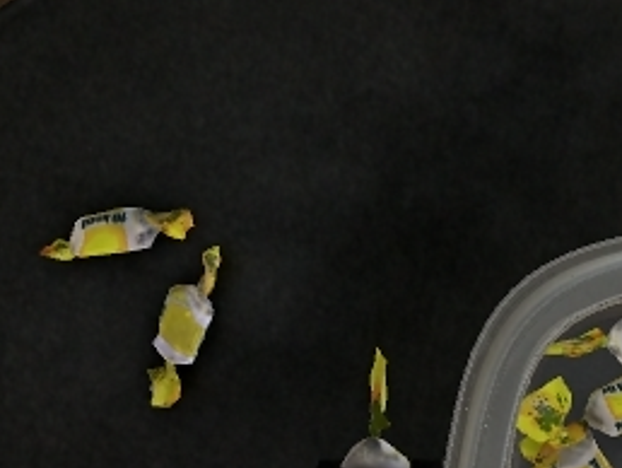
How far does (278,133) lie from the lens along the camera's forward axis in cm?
26.8

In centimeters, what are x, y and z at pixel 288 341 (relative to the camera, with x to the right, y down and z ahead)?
(-0.7, 3.4, 26.9)

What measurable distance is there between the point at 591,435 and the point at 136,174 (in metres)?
0.17

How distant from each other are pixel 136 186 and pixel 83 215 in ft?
0.06

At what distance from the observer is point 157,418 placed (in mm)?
275

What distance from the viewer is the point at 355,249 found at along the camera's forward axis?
266 millimetres

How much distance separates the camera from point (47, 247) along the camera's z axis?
10.68 inches

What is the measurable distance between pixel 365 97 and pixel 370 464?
13.6 cm

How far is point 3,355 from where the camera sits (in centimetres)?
28.0

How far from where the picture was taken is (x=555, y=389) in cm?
24.6

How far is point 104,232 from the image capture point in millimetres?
263

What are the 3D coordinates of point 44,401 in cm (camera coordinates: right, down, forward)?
(-8.5, 5.4, 27.9)

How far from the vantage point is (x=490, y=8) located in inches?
10.22

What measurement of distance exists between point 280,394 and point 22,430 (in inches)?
3.31

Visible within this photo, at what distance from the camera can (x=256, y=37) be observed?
0.27 meters

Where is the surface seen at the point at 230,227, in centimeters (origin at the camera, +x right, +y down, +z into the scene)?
(-2.5, -0.2, 27.1)
